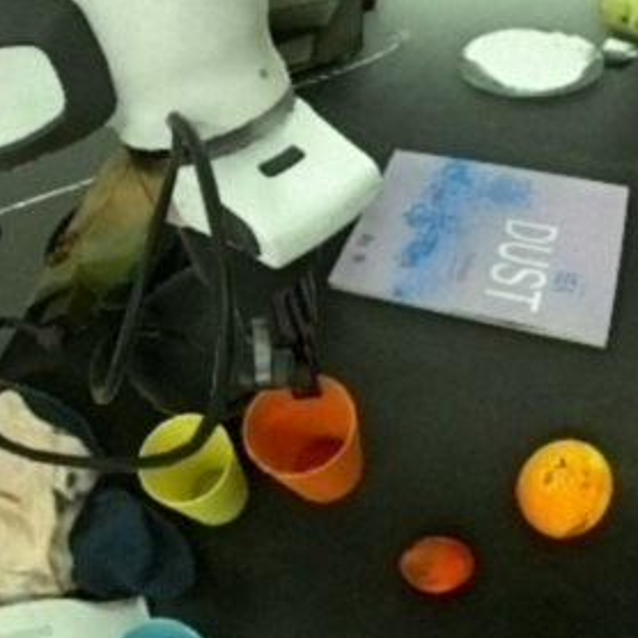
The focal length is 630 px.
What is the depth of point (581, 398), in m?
0.52
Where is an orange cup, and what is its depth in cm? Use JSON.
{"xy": [274, 428], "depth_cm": 44.8}
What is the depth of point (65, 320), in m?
0.27
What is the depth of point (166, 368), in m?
0.60
